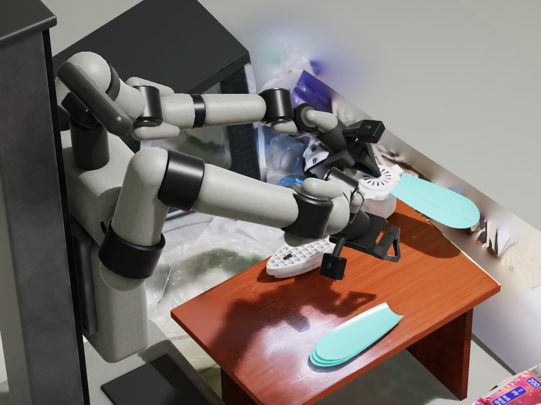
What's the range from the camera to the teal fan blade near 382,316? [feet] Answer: Roughly 13.1 ft.
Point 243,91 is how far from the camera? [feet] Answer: Roughly 14.7 ft.
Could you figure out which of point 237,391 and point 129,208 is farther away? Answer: Point 237,391.
